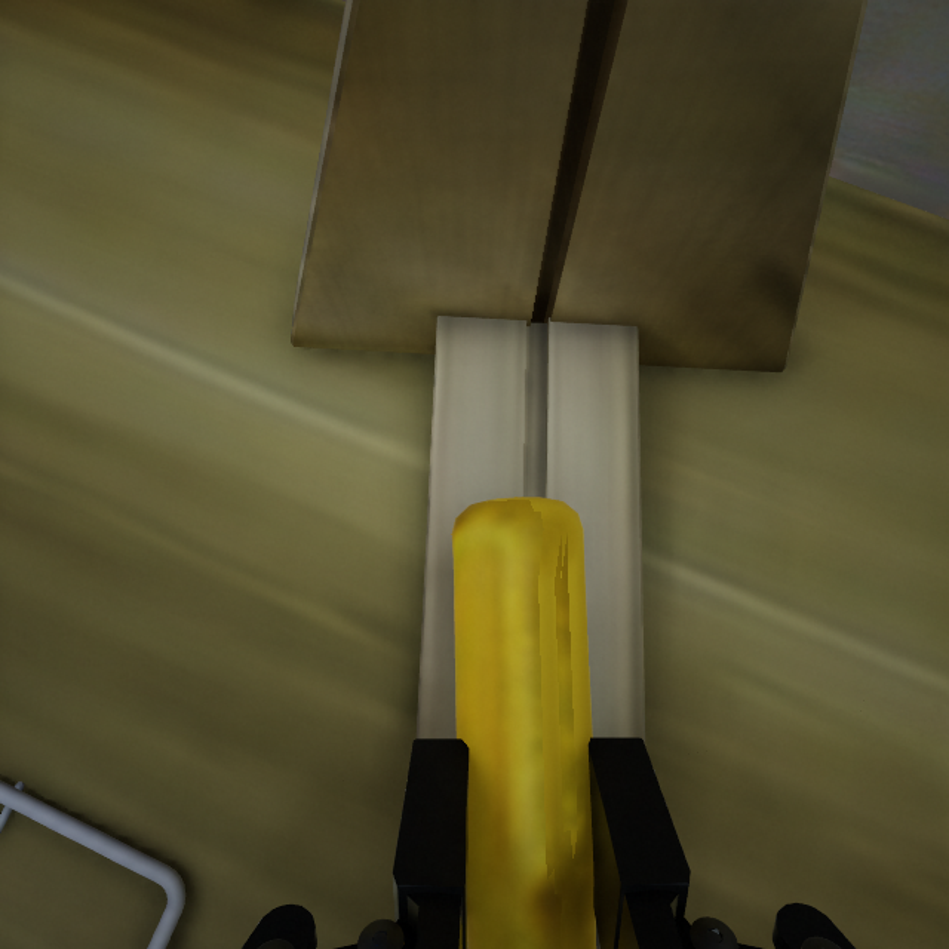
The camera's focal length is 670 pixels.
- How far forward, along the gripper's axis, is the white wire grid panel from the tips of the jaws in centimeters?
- The white wire grid panel is 5 cm ahead.
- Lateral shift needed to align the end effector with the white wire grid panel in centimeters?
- 12 cm to the left or so.
